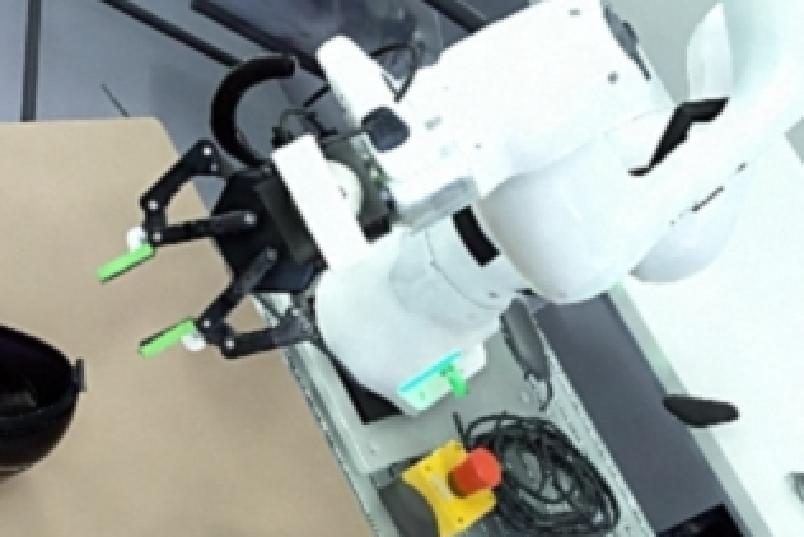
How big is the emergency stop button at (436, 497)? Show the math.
Real span ≈ 11.1 cm
Edge pixels: (397, 524), (495, 460)
Span in the image = √((495 - 397)² + (524 - 460)²) = 117 px
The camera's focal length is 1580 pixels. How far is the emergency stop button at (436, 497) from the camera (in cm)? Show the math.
Distance from the camera = focal length · real span / span in the image = 1580 · 11.1 / 117 = 149.9 cm
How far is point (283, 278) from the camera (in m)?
0.96
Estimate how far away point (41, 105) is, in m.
2.67
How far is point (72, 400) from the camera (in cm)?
99.6
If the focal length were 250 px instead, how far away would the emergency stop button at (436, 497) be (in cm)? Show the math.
Distance from the camera = focal length · real span / span in the image = 250 · 11.1 / 117 = 23.7 cm
